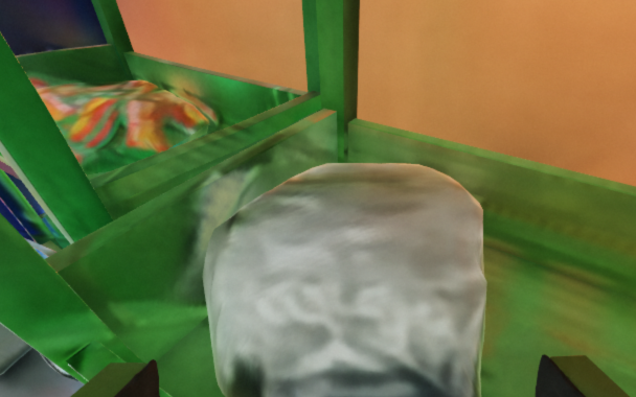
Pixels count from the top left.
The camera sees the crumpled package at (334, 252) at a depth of 4 inches.
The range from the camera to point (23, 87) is 4 inches.
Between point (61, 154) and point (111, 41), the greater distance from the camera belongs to point (111, 41).
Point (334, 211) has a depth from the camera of 4 inches.
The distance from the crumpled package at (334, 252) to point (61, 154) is 4 inches.
